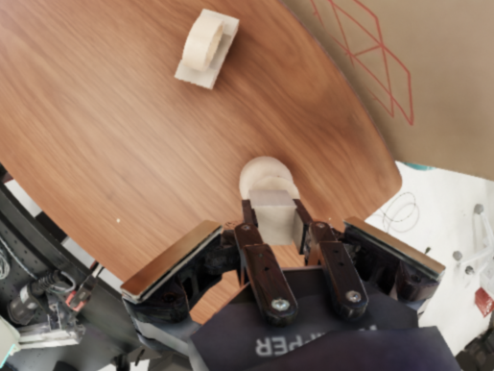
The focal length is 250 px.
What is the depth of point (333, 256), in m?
0.10
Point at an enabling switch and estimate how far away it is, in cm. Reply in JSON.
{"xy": [33, 295], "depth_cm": 29.3}
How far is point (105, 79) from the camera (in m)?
0.18
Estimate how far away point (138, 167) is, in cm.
22.1
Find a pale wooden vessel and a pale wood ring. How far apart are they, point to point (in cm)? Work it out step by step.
Pale wooden vessel: at (262, 168), depth ~ 19.8 cm
Pale wood ring: at (210, 30), depth ~ 12.1 cm
Gap across the image ~ 8.3 cm
Depth gap = 19.8 - 12.1 = 7.7 cm
Distance = sqrt(gap across the image**2 + depth gap**2) = sqrt(8.3**2 + 7.7**2) = 11.3 cm
